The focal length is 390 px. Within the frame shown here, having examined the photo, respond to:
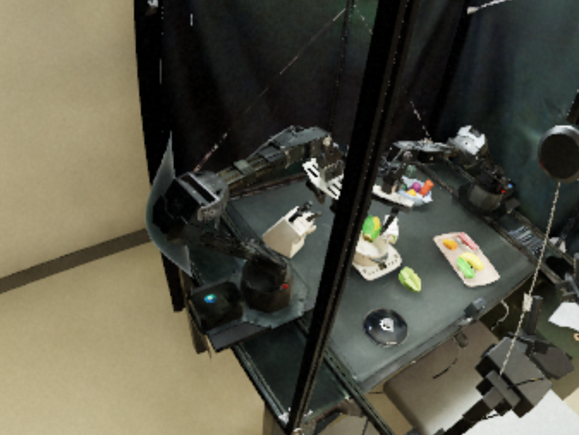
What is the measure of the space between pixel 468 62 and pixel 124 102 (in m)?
1.49

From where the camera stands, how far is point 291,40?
104.4cm

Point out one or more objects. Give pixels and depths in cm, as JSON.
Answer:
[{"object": "pale pink tray", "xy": [492, 274], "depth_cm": 111.5}, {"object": "round lid", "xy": [394, 325], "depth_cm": 92.6}, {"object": "stove", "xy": [365, 275], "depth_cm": 103.7}]

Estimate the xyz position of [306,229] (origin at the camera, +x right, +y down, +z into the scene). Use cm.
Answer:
(4.6, 3.2, 104.6)

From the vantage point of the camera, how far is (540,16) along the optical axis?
3.471ft

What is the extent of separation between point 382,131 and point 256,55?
2.779 feet

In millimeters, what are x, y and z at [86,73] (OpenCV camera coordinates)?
(-860, -619, 1426)

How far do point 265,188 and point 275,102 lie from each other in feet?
1.00

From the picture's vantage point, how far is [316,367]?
0.51 meters

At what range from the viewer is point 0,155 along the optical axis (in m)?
1.38

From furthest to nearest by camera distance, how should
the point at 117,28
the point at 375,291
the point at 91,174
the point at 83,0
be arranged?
1. the point at 91,174
2. the point at 117,28
3. the point at 83,0
4. the point at 375,291

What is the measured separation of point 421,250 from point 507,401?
0.81m

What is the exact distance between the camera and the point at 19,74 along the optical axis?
49.29 inches

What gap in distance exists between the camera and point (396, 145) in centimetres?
92.4

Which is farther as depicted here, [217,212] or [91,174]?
[91,174]

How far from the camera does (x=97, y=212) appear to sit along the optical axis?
6.081ft

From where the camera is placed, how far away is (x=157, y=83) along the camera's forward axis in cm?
89.4

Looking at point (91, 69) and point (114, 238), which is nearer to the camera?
point (91, 69)
